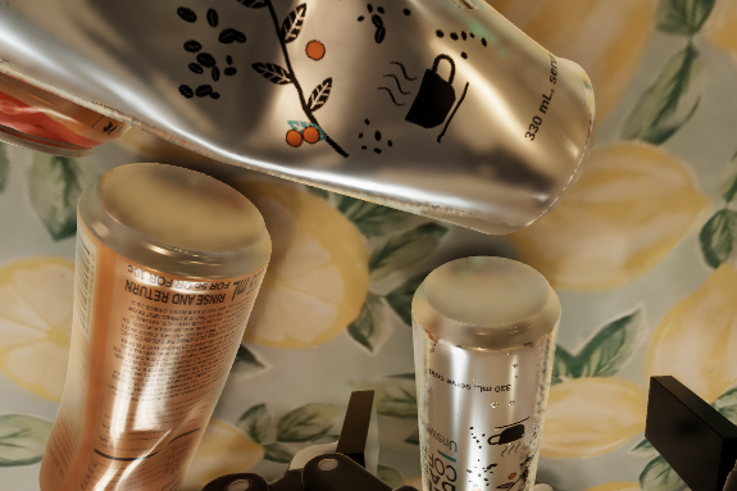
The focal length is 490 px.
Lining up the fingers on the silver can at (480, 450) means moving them 0.004 m to the left and 0.035 m down.
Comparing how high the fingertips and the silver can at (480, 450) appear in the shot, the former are higher.
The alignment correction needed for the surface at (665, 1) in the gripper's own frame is 0.051 m to the right and 0.125 m up.
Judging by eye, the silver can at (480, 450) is 0.198 m from the camera.
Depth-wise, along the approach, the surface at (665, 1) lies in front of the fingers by 0.029 m.
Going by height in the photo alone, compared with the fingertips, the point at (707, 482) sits lower.
